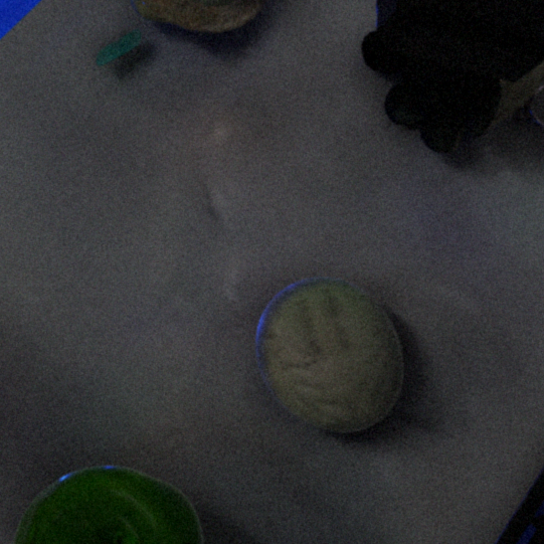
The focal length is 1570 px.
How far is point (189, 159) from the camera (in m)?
0.74
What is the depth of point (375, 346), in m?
0.67
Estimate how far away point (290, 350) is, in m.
0.67
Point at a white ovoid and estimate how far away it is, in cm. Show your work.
Pixel: (311, 348)
Edge pixels: (293, 283), (366, 428)
Size in the image = sqrt((366 - 293)^2 + (428 - 283)^2) = 162 px
Real size: about 7.1 cm
Depth = focal length * real size / size in the image = 1570 * 7.1 / 162 = 68.8 cm
